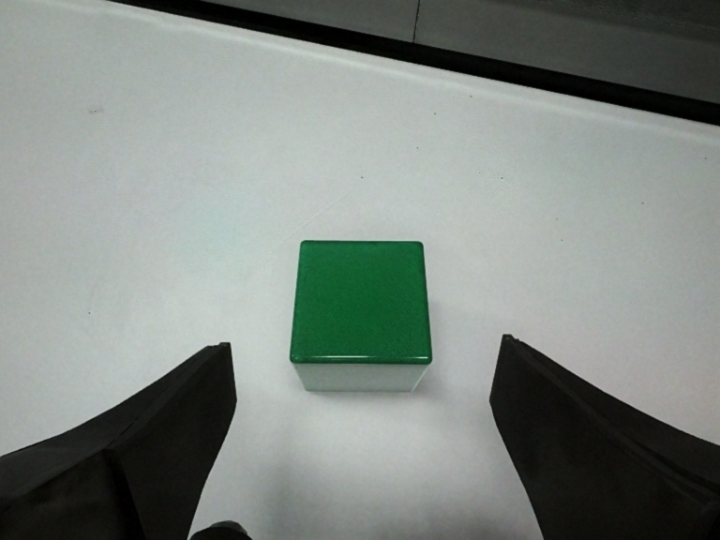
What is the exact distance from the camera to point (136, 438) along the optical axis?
7.1 cm

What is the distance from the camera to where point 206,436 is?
10.1 cm

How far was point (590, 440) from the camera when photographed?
7.4cm

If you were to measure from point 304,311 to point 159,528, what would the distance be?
0.241ft

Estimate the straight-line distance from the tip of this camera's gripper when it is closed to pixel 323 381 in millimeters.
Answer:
40

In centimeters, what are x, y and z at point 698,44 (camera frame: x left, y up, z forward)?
(-20.2, 13.4, 23.5)

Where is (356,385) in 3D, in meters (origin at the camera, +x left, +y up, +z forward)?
(0.001, -0.047, 0.161)

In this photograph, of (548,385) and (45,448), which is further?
(548,385)

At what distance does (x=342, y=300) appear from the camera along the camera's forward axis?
14.1cm

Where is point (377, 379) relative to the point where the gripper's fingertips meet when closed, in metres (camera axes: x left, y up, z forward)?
(-0.007, -0.015, 0.031)

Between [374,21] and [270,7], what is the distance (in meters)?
0.079

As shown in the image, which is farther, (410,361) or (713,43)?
(713,43)

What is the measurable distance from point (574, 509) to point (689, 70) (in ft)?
0.960

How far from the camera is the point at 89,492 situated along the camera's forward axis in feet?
0.199

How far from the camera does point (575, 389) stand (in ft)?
0.284

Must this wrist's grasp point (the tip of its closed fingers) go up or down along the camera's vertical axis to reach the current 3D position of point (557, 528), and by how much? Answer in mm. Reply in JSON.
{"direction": "down", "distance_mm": 28}

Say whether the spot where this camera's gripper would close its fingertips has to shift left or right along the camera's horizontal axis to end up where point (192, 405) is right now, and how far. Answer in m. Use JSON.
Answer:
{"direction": "left", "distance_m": 0.040}

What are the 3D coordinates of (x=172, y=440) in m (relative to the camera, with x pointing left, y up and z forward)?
(0.040, -0.036, 0.083)

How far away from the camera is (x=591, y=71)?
26.5cm

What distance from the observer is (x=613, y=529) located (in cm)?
6.6

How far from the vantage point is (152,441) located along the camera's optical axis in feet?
0.247

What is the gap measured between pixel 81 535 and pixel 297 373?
8.8cm

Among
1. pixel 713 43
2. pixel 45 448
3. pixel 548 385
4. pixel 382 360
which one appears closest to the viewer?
pixel 45 448

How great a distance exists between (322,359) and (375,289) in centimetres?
3.1

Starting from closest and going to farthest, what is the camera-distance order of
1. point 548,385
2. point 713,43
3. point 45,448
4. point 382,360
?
point 45,448 → point 548,385 → point 382,360 → point 713,43

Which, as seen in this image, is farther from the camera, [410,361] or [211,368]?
[410,361]

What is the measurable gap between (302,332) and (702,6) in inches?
10.32
